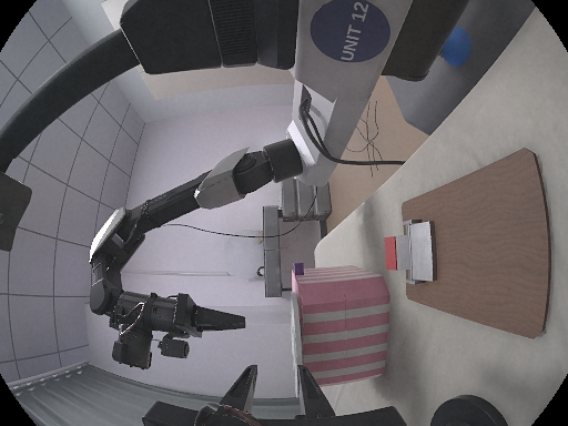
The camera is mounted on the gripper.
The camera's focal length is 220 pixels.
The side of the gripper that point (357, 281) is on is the right.
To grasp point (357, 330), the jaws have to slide right.
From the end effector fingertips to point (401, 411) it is 25 centimetres.
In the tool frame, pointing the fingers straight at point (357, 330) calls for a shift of 12 centimetres to the right and 4 centimetres down.
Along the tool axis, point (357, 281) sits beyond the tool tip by 18 centimetres.
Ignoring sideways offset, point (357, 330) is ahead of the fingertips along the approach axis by 16 centimetres.
